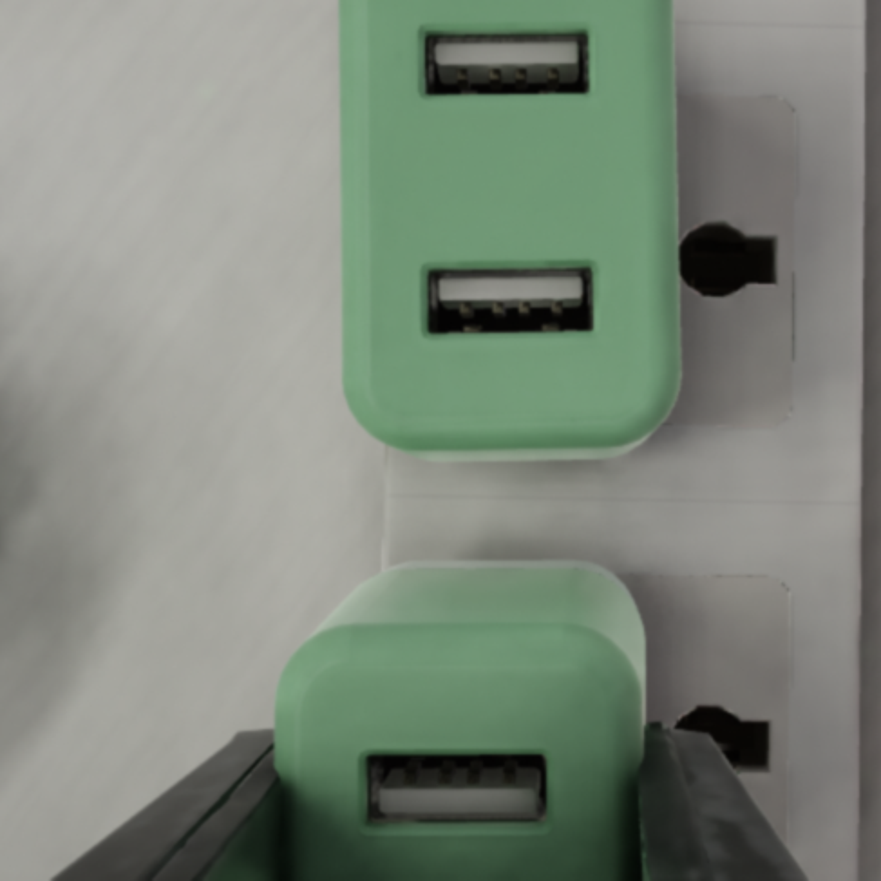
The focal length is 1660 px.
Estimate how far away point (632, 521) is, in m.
0.169
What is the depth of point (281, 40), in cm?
20.3
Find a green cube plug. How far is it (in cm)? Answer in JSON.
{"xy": [525, 234], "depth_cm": 12.4}
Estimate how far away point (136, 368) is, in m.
0.200
